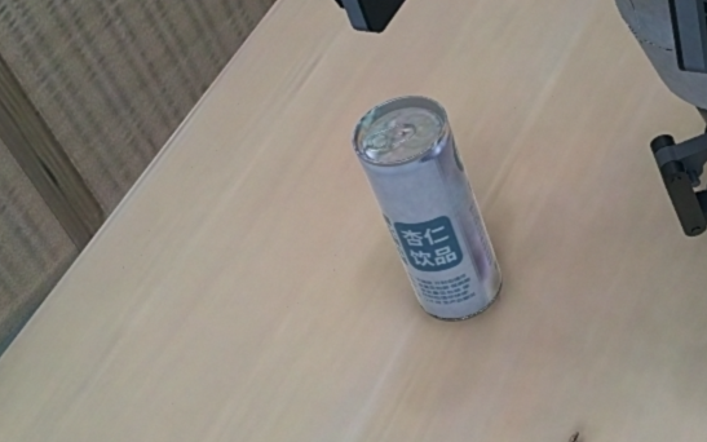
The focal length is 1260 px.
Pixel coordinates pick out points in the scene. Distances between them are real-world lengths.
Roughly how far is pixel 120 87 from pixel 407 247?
1329 millimetres

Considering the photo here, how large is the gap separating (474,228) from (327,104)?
0.826 ft

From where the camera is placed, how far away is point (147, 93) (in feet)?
6.555

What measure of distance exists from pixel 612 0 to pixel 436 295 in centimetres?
30.4

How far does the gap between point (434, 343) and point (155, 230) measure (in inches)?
9.61

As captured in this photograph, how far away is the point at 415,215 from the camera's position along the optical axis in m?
0.679

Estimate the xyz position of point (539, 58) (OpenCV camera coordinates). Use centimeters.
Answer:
(13.1, -11.4, 88.5)

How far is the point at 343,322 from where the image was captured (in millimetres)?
769

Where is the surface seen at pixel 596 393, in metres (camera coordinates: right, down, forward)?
(0.131, 0.093, 0.674)

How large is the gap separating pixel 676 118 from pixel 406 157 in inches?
9.14

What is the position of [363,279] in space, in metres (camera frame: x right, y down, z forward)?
(0.007, 0.037, 0.788)

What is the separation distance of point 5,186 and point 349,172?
1110 mm

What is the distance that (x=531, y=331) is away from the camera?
0.718 metres

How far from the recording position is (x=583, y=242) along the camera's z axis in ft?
2.469

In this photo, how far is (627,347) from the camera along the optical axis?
2.260ft

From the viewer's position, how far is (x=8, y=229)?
6.167 feet

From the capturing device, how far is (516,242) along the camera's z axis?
77.0 cm

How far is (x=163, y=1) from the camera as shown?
1.966 metres
